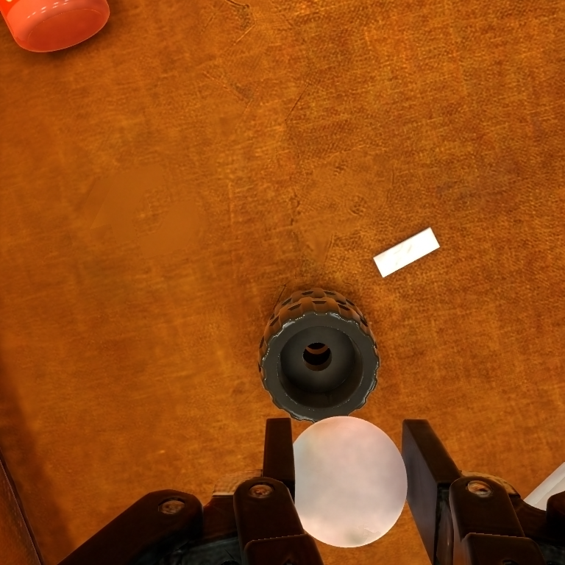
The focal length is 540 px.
distance the toy wheel near (298, 379) to the white ball near (370, 487): 14 centimeters
the toy wheel near (298, 379) z-depth: 28 centimeters
the spot at (471, 46) observed depth: 30 centimeters
